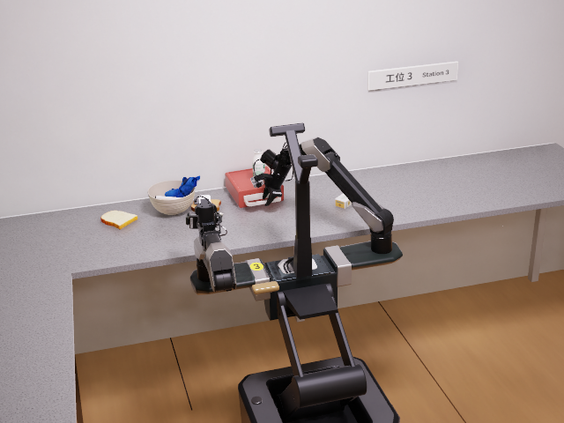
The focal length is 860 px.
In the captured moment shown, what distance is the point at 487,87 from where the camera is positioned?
3903mm

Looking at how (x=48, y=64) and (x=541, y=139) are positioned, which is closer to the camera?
(x=48, y=64)

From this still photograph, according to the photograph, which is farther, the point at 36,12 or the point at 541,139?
the point at 541,139

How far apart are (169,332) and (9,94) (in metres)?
1.328

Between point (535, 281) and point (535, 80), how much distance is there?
3.477 feet

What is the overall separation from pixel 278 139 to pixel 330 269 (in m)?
0.778

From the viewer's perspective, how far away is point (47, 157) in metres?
3.488

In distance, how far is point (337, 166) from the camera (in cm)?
324.5

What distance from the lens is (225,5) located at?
11.212ft

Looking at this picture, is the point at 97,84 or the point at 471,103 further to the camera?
the point at 471,103

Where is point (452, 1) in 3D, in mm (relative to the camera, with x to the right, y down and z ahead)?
(726, -895, 3673)

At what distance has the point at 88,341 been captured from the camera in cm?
391.2

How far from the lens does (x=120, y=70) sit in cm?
341.5

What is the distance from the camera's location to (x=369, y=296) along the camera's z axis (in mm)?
4233

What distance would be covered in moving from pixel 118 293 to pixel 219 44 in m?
1.199

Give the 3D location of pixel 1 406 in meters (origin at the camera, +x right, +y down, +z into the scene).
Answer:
(-0.804, 0.559, 2.471)

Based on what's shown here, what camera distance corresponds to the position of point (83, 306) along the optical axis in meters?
3.827
